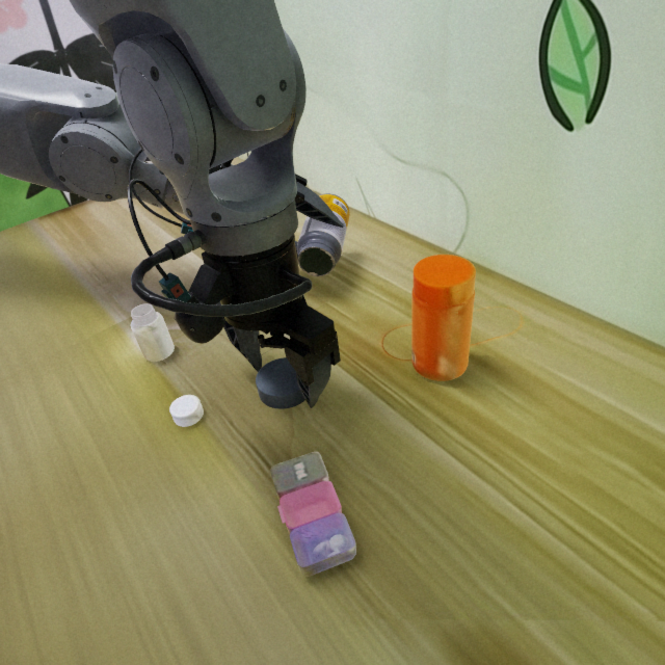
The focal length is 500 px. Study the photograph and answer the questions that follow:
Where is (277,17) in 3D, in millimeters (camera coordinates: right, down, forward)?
(-30, -171, 269)

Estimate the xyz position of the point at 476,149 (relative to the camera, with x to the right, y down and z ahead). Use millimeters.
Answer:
(153, -194, 526)

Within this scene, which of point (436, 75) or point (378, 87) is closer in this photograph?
point (436, 75)

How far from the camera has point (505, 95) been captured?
1.544 feet

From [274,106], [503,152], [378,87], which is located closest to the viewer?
[274,106]

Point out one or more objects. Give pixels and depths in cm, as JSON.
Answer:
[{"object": "orange bottle", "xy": [440, 361], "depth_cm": 44.1}, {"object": "small white bottle", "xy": [147, 324], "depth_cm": 49.6}]

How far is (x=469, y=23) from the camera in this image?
1.522 feet

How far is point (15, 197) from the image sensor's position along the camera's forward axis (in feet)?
2.673

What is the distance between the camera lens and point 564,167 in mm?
459

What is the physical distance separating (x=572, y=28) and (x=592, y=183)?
12.7 cm

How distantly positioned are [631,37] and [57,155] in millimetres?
495

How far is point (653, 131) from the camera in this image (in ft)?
1.272

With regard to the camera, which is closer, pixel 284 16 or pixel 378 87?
pixel 378 87

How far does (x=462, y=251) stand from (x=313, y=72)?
1.056 feet

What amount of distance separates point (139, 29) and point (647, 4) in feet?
1.142

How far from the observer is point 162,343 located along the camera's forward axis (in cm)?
51.2

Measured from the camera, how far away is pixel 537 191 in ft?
1.618

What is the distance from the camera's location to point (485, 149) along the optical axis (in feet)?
1.696
